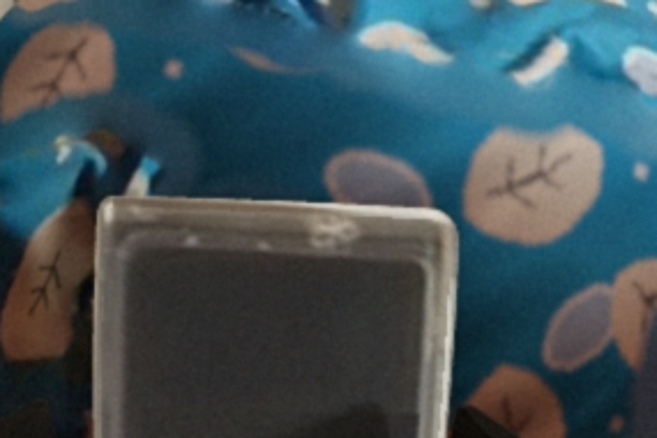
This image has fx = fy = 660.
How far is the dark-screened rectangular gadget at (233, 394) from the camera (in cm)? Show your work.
Physical size ~ 7.5 cm
Edges: (94, 389), (449, 403)
Size in the image = sqrt((449 - 94)**2 + (403 - 389)**2) = 355 px
Depth = focal length * physical size / size in the image = 660 * 7.5 / 355 = 13.9 cm
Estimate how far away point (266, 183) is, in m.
0.15
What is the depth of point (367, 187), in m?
0.15
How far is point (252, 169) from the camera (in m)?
0.16
